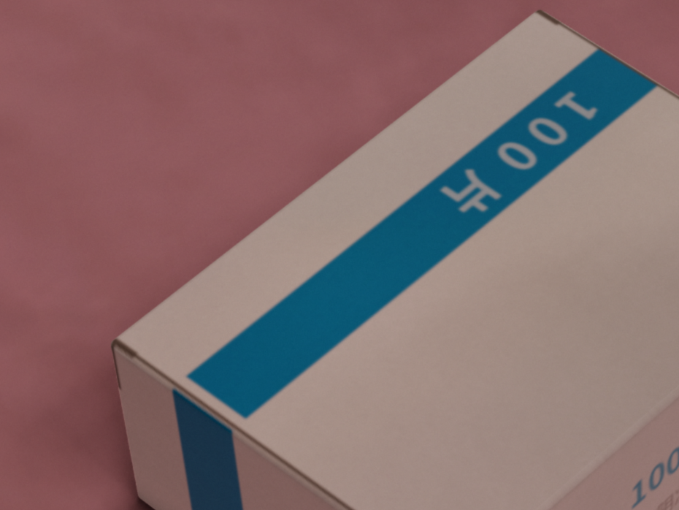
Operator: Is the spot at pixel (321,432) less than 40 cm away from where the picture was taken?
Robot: No
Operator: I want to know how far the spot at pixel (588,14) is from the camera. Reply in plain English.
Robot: Somewhere near 70.7 cm.
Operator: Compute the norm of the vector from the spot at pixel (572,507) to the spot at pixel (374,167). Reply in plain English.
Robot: 9.4 cm
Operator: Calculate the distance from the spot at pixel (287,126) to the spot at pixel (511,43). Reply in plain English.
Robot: It comes to 7.7 cm.
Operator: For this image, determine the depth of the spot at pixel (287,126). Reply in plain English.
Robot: The camera is 68.7 cm from the spot at pixel (287,126).
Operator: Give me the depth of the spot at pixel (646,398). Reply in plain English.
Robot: The spot at pixel (646,398) sits about 55.7 cm away.
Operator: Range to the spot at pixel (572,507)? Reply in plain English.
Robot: 54.8 cm.
